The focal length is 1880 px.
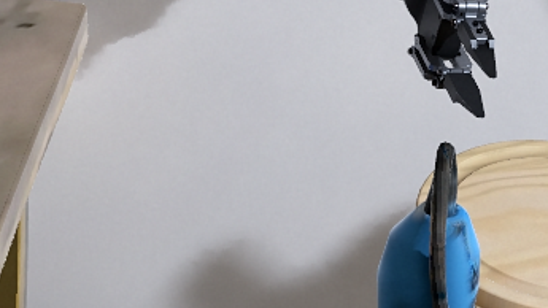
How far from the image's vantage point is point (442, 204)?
3.263 ft

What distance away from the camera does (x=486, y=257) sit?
1352 mm

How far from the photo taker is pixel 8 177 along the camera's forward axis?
32.60 inches

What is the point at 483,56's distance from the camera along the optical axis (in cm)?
146.3

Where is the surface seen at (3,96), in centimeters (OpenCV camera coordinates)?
(-12.7, -2.7, 88.0)

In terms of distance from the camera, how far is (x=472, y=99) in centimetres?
149.1

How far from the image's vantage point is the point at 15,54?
91.1 centimetres

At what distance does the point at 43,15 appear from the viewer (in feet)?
3.094

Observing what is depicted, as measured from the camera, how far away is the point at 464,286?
3.374 ft

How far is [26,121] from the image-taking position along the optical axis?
0.864 metres
